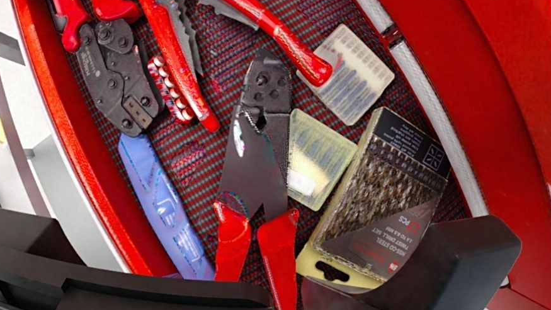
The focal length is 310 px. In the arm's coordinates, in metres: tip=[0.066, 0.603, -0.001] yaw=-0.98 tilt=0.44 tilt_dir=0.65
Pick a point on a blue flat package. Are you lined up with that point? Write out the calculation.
Blue flat package: at (164, 218)
Where the gripper would land: (245, 256)
Gap right in the picture ≈ -0.055 m
Gap up in the picture ≈ 0.020 m
Picture right, in the arm's axes = (cos(yaw), sin(yaw)) = (cos(-0.98), sin(-0.98)) = (0.557, -0.830)
Picture up, in the arm's axes = (-sin(yaw), cos(yaw)) = (0.830, 0.557)
Move = gap right × picture right + gap up × picture up = -0.055 × (0.557, -0.830) + 0.020 × (0.830, 0.557) = (-0.014, 0.057) m
Goal = tip + move = (0.066, 0.603) + (-0.014, 0.057) = (0.052, 0.660) m
Length of the move = √((-0.014)² + 0.057²) = 0.059 m
Lined up (within 0.02 m)? 0.059 ≥ 0.02, so no
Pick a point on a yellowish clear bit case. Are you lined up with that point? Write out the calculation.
Yellowish clear bit case: at (322, 153)
Where the gripper would land: (245, 256)
Gap right in the picture ≈ 0.049 m
Gap up in the picture ≈ 0.066 m
Picture right, in the arm's axes = (cos(yaw), sin(yaw)) = (cos(-0.98), sin(-0.98)) = (0.557, -0.830)
Picture up, in the arm's axes = (-sin(yaw), cos(yaw)) = (0.830, 0.557)
Move = gap right × picture right + gap up × picture up = 0.049 × (0.557, -0.830) + 0.066 × (0.830, 0.557) = (0.082, -0.004) m
Goal = tip + move = (0.066, 0.603) + (0.082, -0.004) = (0.148, 0.599) m
Length of the move = √(0.082² + (-0.004)²) = 0.082 m
Lined up (within 0.02 m)? 0.082 ≥ 0.02, so no
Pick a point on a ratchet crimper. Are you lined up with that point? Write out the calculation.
Ratchet crimper: at (112, 91)
Where the gripper would land: (245, 256)
Gap right in the picture ≈ -0.092 m
Gap up in the picture ≈ 0.106 m
Picture right, in the arm's axes = (cos(yaw), sin(yaw)) = (cos(-0.98), sin(-0.98)) = (0.557, -0.830)
Picture up, in the arm's axes = (-sin(yaw), cos(yaw)) = (0.830, 0.557)
Move = gap right × picture right + gap up × picture up = -0.092 × (0.557, -0.830) + 0.106 × (0.830, 0.557) = (0.037, 0.135) m
Goal = tip + move = (0.066, 0.603) + (0.037, 0.135) = (0.103, 0.738) m
Length of the move = √(0.037² + 0.135²) = 0.140 m
Lined up (within 0.02 m)? 0.140 ≥ 0.02, so no
